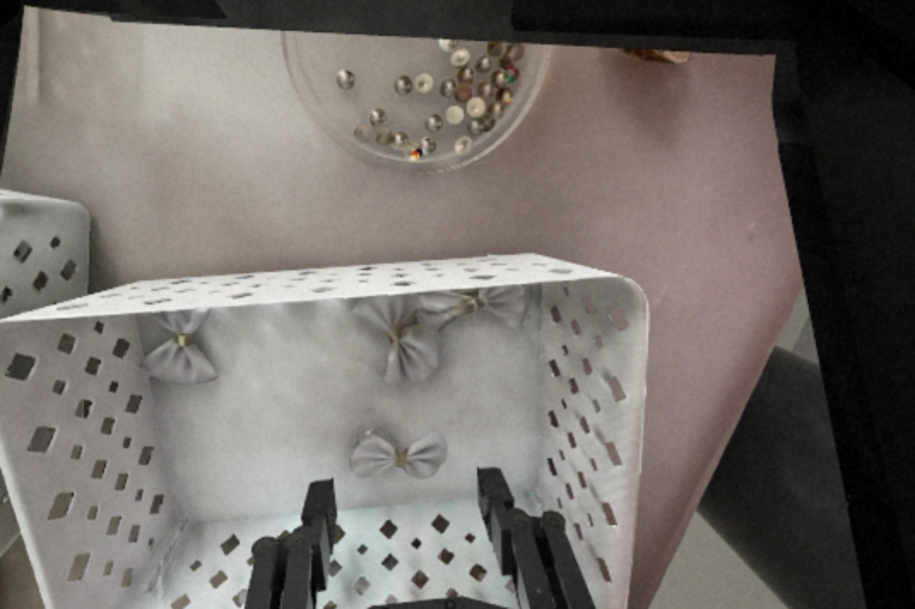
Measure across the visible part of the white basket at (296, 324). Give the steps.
Real size ≈ 19.1 cm
Edge pixels: (15, 511), (644, 419)
Size in pixels = √((644 − 15)² + (511 − 419)²) = 636 px
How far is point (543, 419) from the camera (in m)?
0.191
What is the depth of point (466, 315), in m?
0.178
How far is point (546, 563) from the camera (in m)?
0.135
